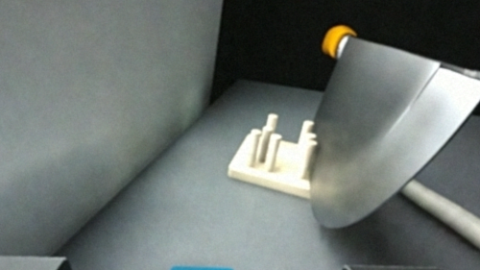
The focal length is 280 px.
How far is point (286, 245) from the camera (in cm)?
21.1
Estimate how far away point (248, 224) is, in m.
0.229
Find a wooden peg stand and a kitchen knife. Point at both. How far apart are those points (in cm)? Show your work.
Wooden peg stand: at (261, 165), depth: about 29.8 cm
Kitchen knife: at (377, 137), depth: about 13.6 cm
Offset across the image: about 2.3 cm
Depth offset = 29.8 - 13.6 = 16.2 cm
Distance = sqrt(offset across the image^2 + depth offset^2) = sqrt(2.3^2 + 16.2^2) = 16.4 cm
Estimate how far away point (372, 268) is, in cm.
4.9
